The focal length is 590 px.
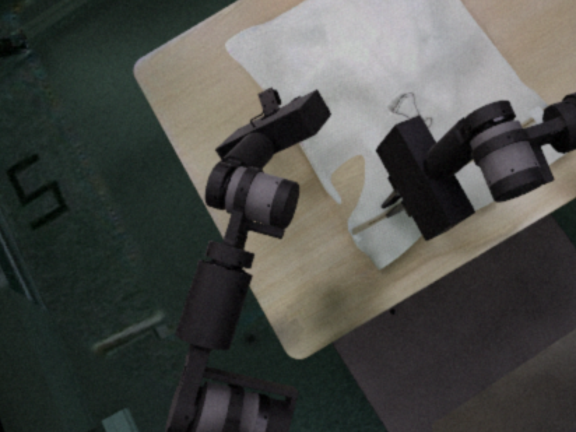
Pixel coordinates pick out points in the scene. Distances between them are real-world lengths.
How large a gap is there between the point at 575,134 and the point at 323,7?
53.8 cm

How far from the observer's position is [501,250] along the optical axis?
120.4 centimetres

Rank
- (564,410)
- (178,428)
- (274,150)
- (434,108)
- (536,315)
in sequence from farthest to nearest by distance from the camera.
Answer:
1. (536,315)
2. (434,108)
3. (274,150)
4. (178,428)
5. (564,410)

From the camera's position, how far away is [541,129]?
0.618 metres

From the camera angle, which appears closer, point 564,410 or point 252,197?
point 564,410

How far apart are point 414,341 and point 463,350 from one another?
0.337ft

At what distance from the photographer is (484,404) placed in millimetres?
560

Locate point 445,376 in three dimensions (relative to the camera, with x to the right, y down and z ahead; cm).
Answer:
(32.7, 33.3, 119.4)

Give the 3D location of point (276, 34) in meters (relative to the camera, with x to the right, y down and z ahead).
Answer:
(-0.019, -0.315, 1.021)

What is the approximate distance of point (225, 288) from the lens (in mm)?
688

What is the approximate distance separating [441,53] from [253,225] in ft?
1.526

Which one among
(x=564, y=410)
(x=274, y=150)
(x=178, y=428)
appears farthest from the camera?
(x=274, y=150)

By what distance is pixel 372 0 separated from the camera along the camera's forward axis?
979mm

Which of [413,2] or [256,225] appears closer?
[256,225]

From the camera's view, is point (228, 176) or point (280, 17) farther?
point (280, 17)

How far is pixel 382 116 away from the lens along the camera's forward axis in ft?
3.120

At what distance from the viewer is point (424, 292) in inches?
48.15

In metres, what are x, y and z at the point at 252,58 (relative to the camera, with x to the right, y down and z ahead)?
(-0.060, -0.274, 1.027)

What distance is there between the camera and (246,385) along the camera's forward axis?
71.1cm

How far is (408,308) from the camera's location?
1.225 meters

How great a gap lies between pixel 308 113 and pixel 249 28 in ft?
1.013

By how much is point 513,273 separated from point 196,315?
76.8cm

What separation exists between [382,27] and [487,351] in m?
0.685
